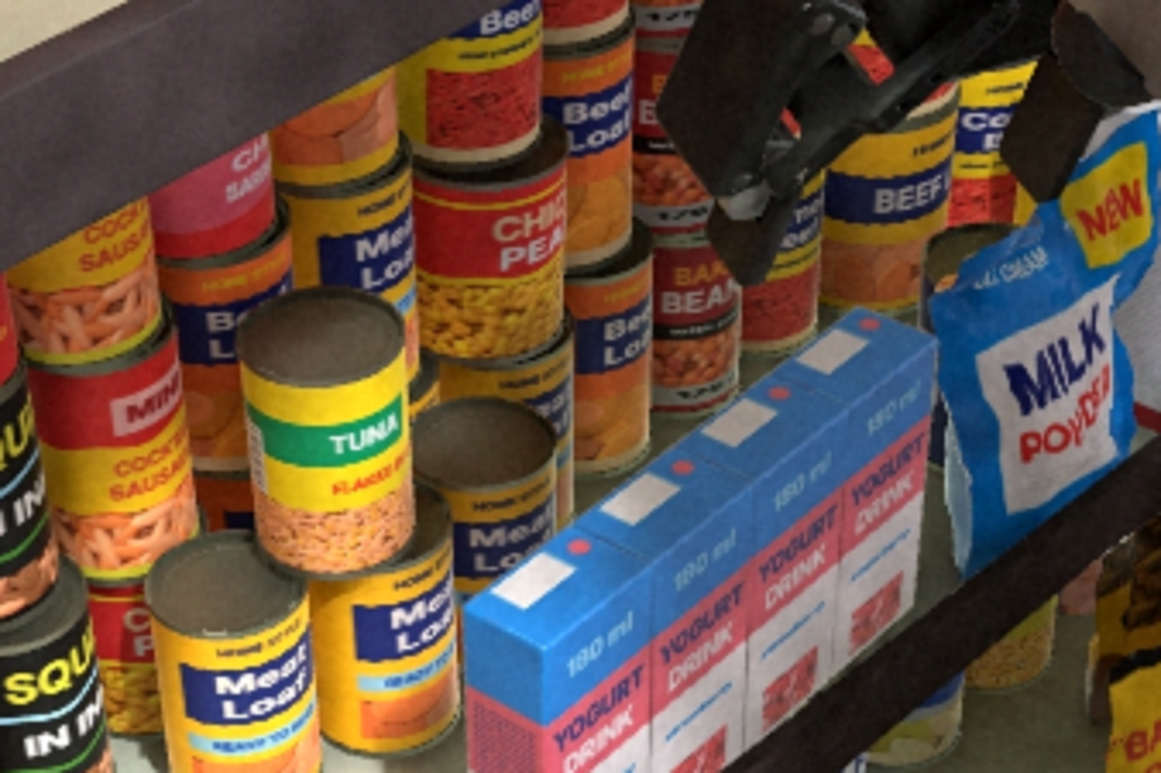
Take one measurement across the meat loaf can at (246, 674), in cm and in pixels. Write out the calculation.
Physical size ≈ 5.0 cm
Opposite edges: (158, 682), (311, 669)
Size in pixels = √((311 - 158)² + (682 - 669)²) = 154 px
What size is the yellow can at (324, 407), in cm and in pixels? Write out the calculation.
Physical size ≈ 9.4 cm
Opposite edges: (318, 285), (334, 579)
Size in pixels = √((334 - 318)² + (579 - 285)²) = 294 px
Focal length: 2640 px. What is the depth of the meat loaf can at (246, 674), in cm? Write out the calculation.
Distance from the camera = focal length × physical size / size in pixels = 2640 × 5.0 / 154 = 85.7 cm
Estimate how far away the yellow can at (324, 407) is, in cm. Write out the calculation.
Distance from the camera = focal length × physical size / size in pixels = 2640 × 9.4 / 294 = 84.4 cm
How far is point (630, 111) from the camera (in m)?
0.945
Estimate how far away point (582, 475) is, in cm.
101.4
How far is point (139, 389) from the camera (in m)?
0.825
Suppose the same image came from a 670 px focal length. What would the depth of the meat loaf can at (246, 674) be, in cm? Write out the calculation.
Distance from the camera = focal length × physical size / size in pixels = 670 × 5.0 / 154 = 21.8 cm
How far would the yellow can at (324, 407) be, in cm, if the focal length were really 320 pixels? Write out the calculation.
Distance from the camera = focal length × physical size / size in pixels = 320 × 9.4 / 294 = 10.2 cm
